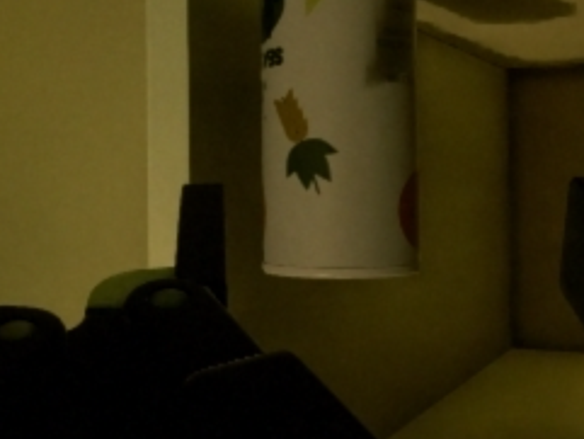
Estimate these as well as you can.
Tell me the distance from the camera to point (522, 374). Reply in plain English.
The distance from the camera to point (522, 374) comes out to 535 millimeters.

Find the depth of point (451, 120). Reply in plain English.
The distance from the camera to point (451, 120) is 494 millimeters.

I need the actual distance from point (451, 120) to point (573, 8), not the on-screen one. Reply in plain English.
The segment joining point (451, 120) and point (573, 8) has a length of 109 millimeters.

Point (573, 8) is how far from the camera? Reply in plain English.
From where the picture was taken, point (573, 8) is about 396 millimeters away.

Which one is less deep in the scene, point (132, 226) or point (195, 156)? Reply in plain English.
In the depth comparison of point (132, 226) and point (195, 156), the closer one is point (195, 156).

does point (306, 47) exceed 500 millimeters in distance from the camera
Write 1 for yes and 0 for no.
0

